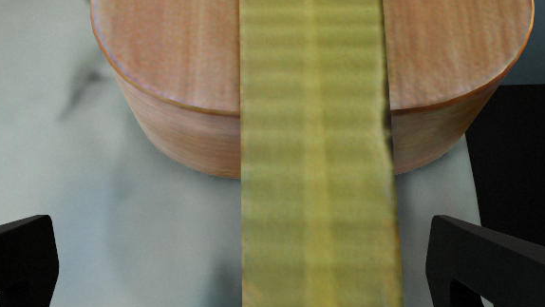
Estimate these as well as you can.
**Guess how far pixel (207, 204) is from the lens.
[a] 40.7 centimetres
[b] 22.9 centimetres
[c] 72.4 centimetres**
b

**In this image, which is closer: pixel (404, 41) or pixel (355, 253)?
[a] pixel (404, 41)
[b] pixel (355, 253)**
b

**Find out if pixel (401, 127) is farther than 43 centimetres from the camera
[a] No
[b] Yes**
a

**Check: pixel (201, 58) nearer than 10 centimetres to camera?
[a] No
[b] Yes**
a

